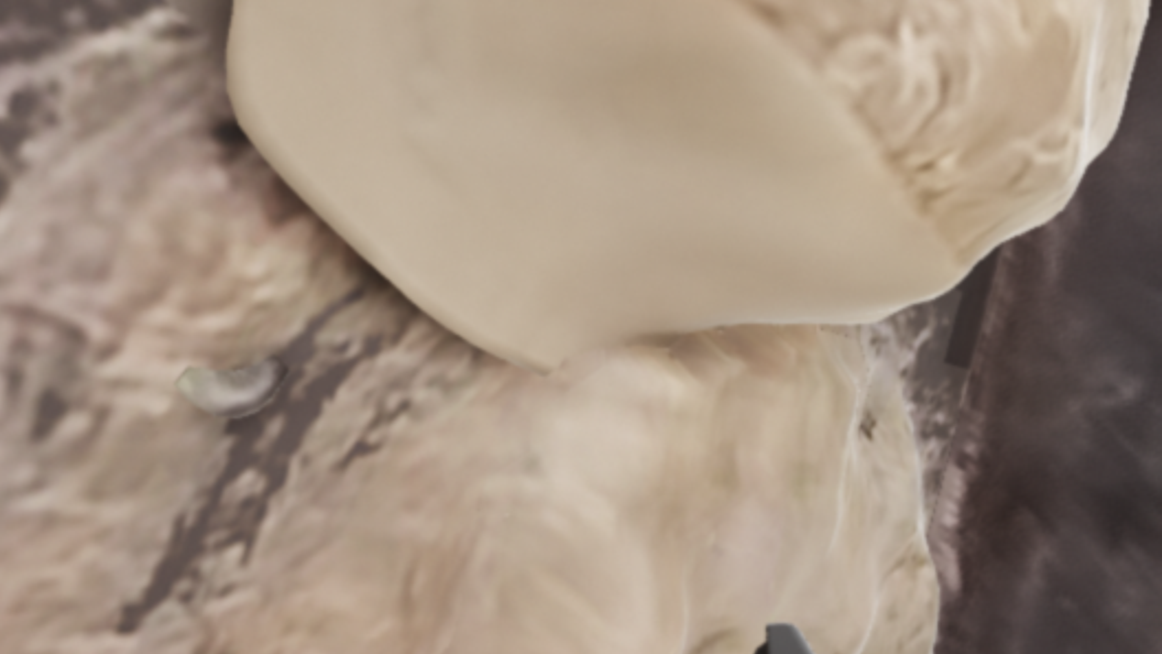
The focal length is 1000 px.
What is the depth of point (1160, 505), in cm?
41.0
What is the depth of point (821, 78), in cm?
19.5
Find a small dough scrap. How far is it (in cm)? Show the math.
Position in the image: (240, 384)
Edges: (184, 395), (283, 382)
Span in the image = sqrt((283 - 184)**2 + (395 - 382)**2) = 100 px
Physical span ~ 1.8 cm
Distance from the camera = focal length * physical span / span in the image = 1000 * 1.8 / 100 = 18.0 cm
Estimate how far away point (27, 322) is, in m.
0.17
